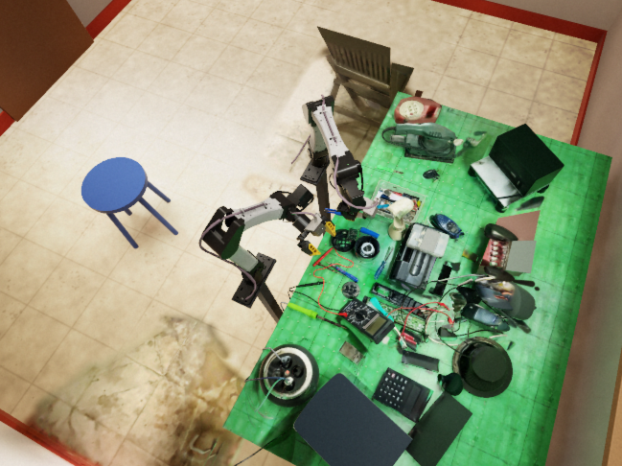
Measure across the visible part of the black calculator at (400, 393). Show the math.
True size ≈ 16.5 cm
Endpoints: (379, 382), (425, 407)
Size in pixels = √((425 − 379)² + (407 − 382)²) = 52 px
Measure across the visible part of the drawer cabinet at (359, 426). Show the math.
True size ≈ 19.7 cm
Endpoints: (326, 462), (378, 407)
Size in pixels = √((378 − 326)² + (462 − 407)²) = 76 px
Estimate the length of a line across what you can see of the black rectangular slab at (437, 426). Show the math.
True size ≈ 23.0 cm
Endpoints: (415, 459), (457, 400)
Size in pixels = √((457 − 415)² + (459 − 400)²) = 72 px
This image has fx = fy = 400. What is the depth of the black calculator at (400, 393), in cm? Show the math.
Depth = focal length × true size ÷ size in pixels = 400 × 16.5 ÷ 52 = 126.9 cm
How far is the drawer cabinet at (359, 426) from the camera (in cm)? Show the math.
Depth = focal length × true size ÷ size in pixels = 400 × 19.7 ÷ 76 = 103.7 cm
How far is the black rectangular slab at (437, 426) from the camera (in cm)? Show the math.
Depth = focal length × true size ÷ size in pixels = 400 × 23.0 ÷ 72 = 127.8 cm
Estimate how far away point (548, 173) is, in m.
1.492
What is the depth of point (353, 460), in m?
1.055
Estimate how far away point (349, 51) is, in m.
2.408
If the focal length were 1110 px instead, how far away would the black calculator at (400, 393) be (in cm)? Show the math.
Depth = focal length × true size ÷ size in pixels = 1110 × 16.5 ÷ 52 = 352.2 cm
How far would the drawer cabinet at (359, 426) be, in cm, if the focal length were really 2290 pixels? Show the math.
Depth = focal length × true size ÷ size in pixels = 2290 × 19.7 ÷ 76 = 593.6 cm
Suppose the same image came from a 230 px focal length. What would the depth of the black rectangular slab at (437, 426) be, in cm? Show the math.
Depth = focal length × true size ÷ size in pixels = 230 × 23.0 ÷ 72 = 73.5 cm
